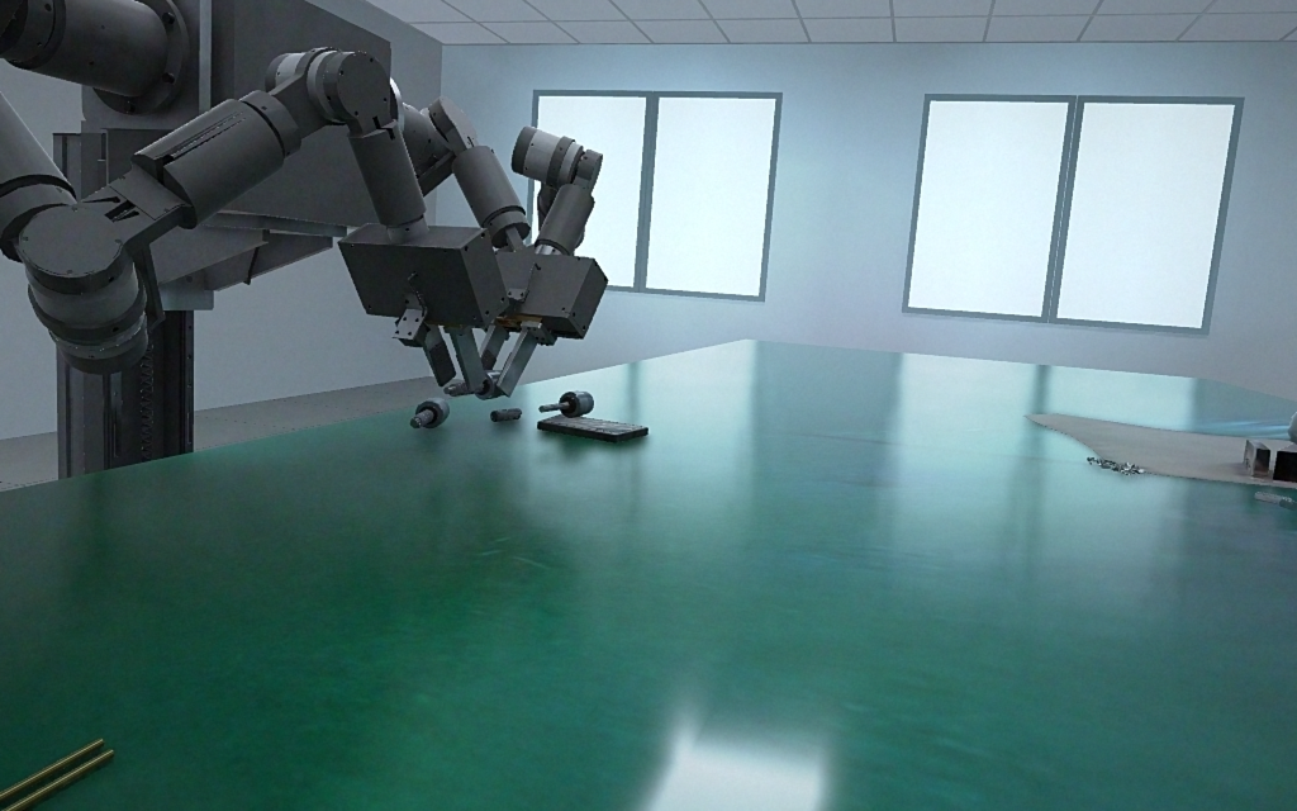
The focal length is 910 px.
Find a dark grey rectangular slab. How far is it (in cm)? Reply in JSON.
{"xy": [594, 427], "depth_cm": 104.1}
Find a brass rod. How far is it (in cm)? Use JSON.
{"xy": [94, 764], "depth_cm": 30.9}
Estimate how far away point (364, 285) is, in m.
0.92
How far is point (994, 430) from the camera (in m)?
1.34
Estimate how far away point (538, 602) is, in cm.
49.9
